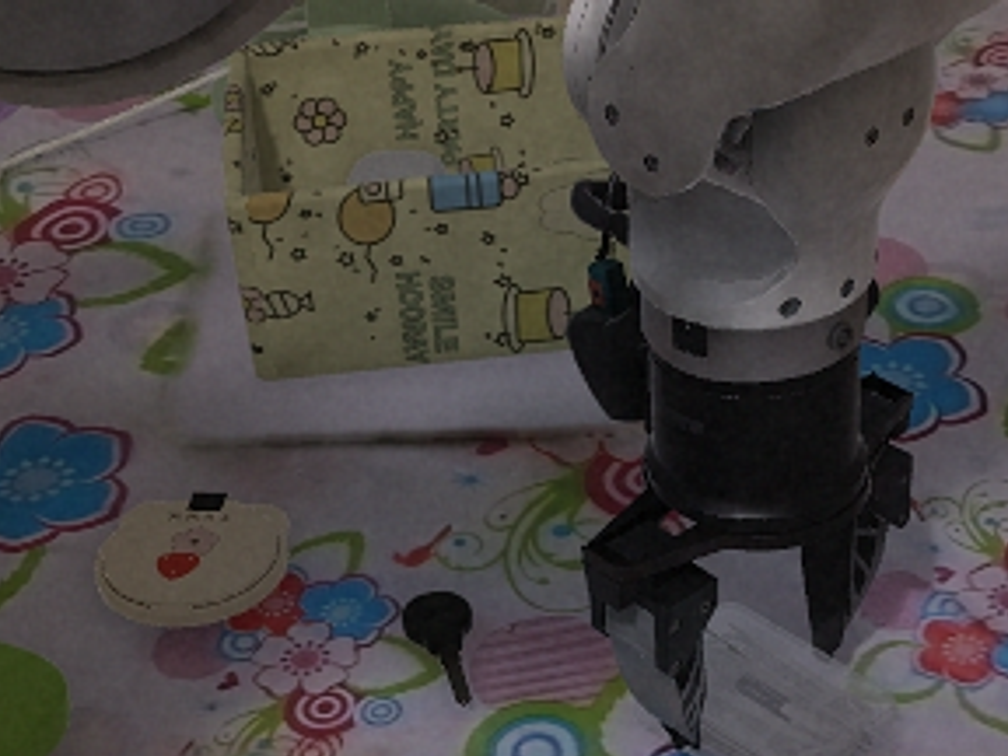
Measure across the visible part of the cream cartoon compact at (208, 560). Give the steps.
True size ≈ 7.9 cm
Opposite edges: (94, 560), (287, 560)
Size in the image = 287 - 94 = 193 px
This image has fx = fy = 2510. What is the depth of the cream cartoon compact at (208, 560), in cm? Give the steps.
Distance = focal length × true size / size in the image = 2510 × 7.9 / 193 = 102.7 cm
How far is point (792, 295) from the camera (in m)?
0.787
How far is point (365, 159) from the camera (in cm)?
122.4
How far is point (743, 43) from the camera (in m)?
0.700
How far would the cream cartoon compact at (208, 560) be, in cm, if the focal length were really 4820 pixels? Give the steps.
Distance = focal length × true size / size in the image = 4820 × 7.9 / 193 = 197.3 cm
